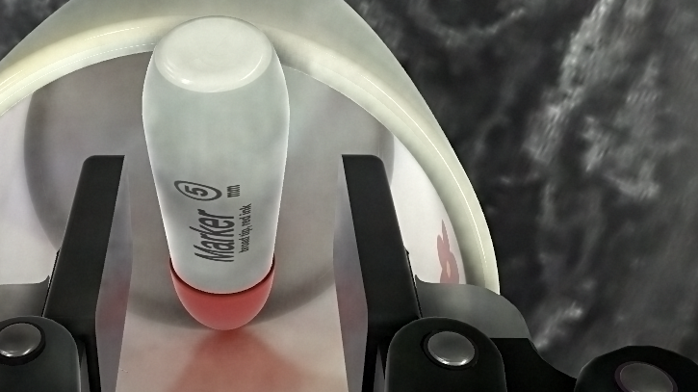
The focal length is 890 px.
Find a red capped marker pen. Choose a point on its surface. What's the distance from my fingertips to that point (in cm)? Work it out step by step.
Where the fingertips would meet: at (232, 206), depth ≈ 13.9 cm
Red capped marker pen: at (237, 152), depth ≈ 11.7 cm
Ahead = object depth - fingertip depth = 11.7 - 13.9 = -2.2 cm
Right of the fingertips ≈ 0.1 cm
Down from the fingertips ≈ -0.9 cm
Total distance = √(ahead² + right² + down²) = √((-2.2)² + 0.1² + (-0.9)²) = 2.4 cm
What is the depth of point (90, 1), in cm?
14.6
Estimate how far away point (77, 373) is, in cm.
9.1
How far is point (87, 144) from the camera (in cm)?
22.3
